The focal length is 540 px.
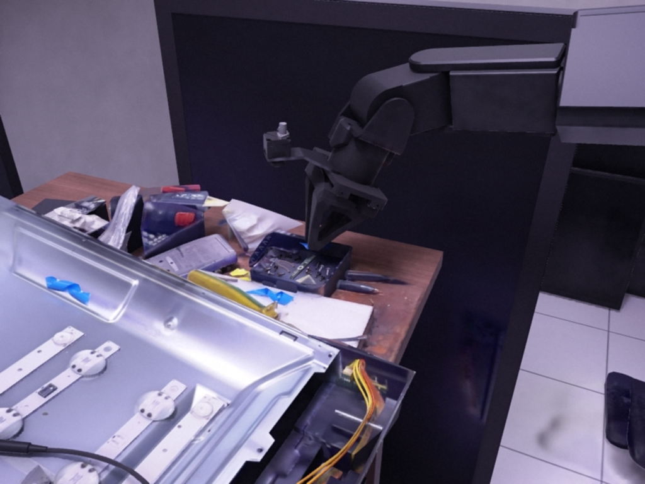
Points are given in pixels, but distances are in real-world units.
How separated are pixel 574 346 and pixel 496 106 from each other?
133.4 centimetres

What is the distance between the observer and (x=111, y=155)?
132.9 centimetres

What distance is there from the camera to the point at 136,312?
49.2 cm

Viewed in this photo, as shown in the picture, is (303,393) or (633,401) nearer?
(303,393)

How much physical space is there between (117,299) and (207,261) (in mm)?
179

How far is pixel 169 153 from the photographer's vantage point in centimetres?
151.0

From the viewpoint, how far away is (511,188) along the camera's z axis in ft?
2.371

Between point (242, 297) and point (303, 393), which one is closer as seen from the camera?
point (303, 393)

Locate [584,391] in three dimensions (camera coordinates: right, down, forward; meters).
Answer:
(0.717, 0.407, 1.488)

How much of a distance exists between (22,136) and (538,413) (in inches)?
54.48

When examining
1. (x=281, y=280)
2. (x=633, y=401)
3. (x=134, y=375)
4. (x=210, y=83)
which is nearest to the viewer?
(x=134, y=375)

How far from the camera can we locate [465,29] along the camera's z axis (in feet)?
2.144

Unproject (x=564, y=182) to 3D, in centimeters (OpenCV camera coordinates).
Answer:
(30.7, -7.6, 69.1)

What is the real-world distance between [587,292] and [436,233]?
1240mm

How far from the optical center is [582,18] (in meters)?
0.481

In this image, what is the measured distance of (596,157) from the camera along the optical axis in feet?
5.852

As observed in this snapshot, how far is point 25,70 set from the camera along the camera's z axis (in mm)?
1080
